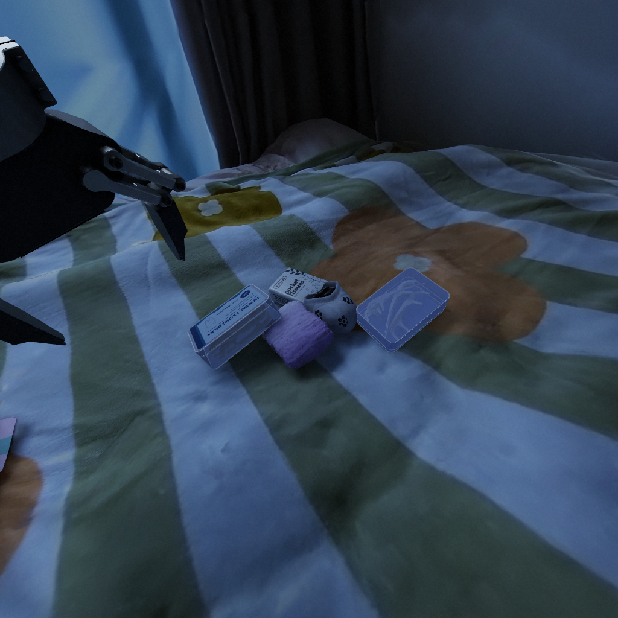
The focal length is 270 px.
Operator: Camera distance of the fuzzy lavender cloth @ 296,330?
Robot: 25.9 centimeters
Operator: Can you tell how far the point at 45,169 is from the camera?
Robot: 12.1 centimeters
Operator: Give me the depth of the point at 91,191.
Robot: 13.4 centimeters
